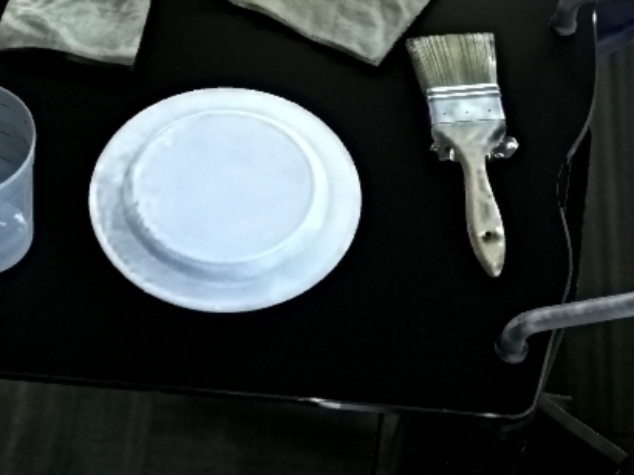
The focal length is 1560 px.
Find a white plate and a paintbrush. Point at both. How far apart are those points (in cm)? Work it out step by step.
White plate: at (169, 186), depth ≈ 108.9 cm
Paintbrush: at (458, 68), depth ≈ 113.1 cm
Gap across the image ≈ 22.8 cm
Depth gap = 113.1 - 108.9 = 4.2 cm
Total distance = √(gap across the image² + depth gap²) = √(22.8² + 4.2²) = 23.2 cm
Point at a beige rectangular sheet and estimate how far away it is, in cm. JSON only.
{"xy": [78, 10], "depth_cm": 118.0}
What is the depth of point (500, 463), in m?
1.268
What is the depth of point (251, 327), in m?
1.044
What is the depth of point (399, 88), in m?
1.144
